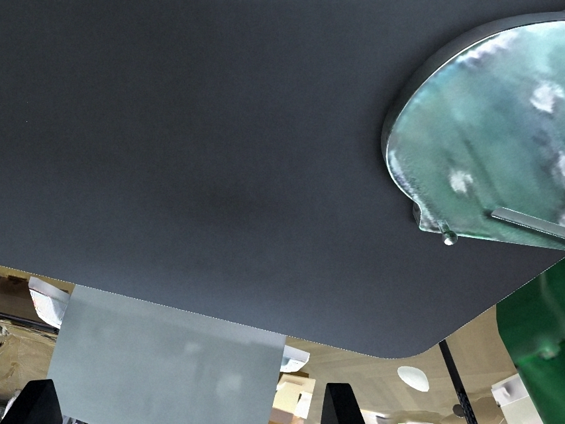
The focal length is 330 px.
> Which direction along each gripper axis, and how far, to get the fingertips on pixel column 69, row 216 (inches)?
6.6 inches to the left / 1.8 inches down / 9.6 inches forward
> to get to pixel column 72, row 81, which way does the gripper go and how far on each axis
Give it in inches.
4.5 inches to the left / 3.7 inches up / 7.5 inches forward
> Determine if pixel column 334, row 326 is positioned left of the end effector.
No
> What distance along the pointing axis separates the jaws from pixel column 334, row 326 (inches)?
~10.3 inches
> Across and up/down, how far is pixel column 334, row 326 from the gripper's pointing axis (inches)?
5.9 inches to the right / 8.4 inches down
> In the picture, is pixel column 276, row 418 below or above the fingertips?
Below
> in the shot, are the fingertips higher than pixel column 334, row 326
No
